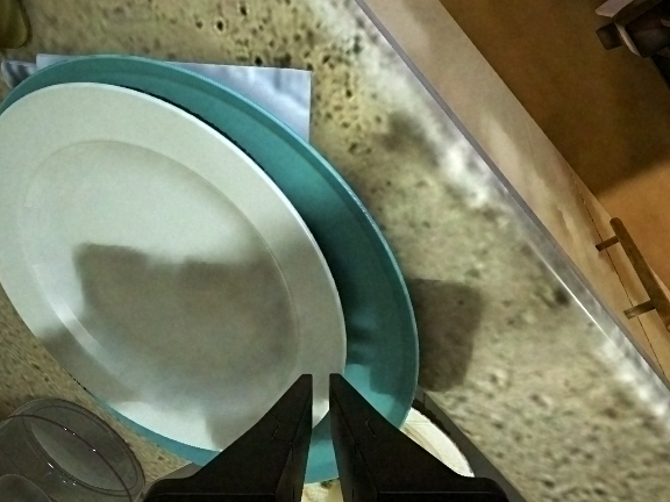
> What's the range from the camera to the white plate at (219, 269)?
22.6 cm
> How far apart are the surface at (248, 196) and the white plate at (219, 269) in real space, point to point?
6.3 cm
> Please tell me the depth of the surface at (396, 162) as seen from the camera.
18.2 cm
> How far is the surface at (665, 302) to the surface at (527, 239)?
27.2 cm
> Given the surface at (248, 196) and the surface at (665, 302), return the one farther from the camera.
the surface at (665, 302)
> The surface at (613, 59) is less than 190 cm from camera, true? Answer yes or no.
yes
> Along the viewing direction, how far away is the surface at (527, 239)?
18.2 cm
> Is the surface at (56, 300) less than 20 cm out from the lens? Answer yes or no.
no
